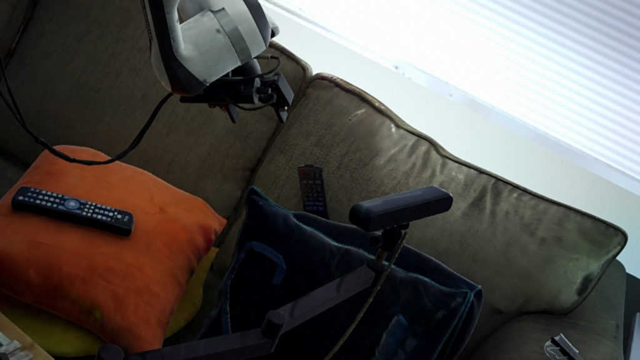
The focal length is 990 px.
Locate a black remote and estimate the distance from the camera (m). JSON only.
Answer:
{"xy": [111, 217], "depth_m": 1.739}

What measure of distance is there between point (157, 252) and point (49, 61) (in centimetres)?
57.3

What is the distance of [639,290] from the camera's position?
2356mm

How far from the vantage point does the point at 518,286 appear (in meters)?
1.918

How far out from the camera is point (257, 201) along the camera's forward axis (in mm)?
1786

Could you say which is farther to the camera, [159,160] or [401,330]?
[159,160]

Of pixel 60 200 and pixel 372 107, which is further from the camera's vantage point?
pixel 372 107

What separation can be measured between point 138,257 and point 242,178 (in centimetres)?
40.5

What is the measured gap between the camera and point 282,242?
1.725 metres

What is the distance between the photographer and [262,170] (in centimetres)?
205.1

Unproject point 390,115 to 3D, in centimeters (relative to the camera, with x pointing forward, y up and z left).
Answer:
(203.5, 13.2, -14.5)

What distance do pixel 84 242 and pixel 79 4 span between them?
2.037ft

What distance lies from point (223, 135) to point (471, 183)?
51.3 centimetres

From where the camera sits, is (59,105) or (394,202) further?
(59,105)

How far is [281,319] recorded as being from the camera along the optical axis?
1205mm

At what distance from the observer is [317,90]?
2.035 m

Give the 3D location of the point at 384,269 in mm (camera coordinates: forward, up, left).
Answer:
(1375, -124, -89)

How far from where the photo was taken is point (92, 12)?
2.080m
